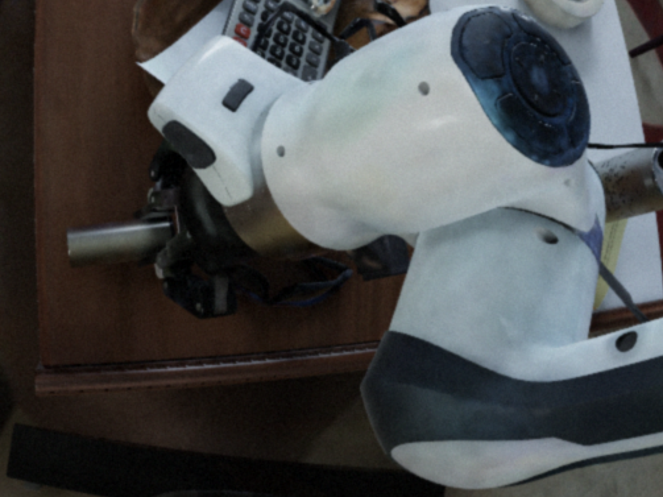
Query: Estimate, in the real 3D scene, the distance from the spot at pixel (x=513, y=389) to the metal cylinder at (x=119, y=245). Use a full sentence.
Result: The 3D distance between the spot at pixel (x=513, y=389) and the metal cylinder at (x=119, y=245) comes to 331 millimeters.
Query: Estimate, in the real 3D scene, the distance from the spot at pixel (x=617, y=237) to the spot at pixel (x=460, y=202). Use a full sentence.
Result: The 3D distance between the spot at pixel (x=617, y=237) and the spot at pixel (x=460, y=202) comes to 514 millimeters.
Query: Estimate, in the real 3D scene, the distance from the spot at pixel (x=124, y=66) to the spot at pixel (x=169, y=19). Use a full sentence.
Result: The 3D distance between the spot at pixel (x=124, y=66) and the spot at pixel (x=169, y=19) comes to 59 millimeters.
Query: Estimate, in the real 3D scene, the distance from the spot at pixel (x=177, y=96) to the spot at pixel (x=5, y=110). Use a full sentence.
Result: The 3D distance between the spot at pixel (x=177, y=96) and the spot at pixel (x=5, y=110) comes to 706 millimeters.
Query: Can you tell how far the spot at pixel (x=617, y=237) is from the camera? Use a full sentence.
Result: In camera coordinates, the spot at pixel (x=617, y=237) has a depth of 713 millimeters.
